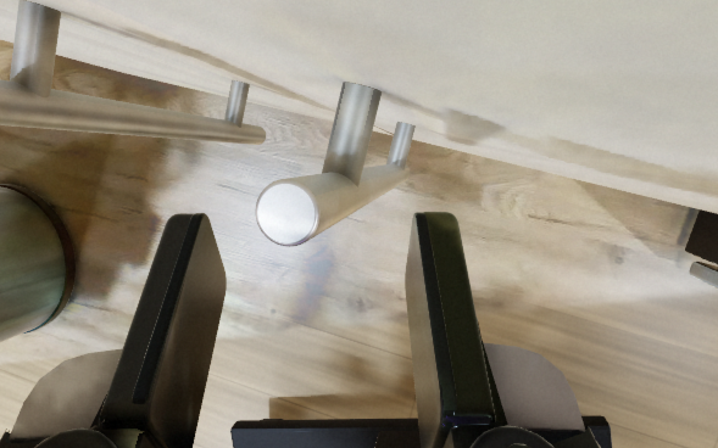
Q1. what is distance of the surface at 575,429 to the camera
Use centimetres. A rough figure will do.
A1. 6 cm.

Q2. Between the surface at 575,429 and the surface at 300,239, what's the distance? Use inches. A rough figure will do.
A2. 2 in.

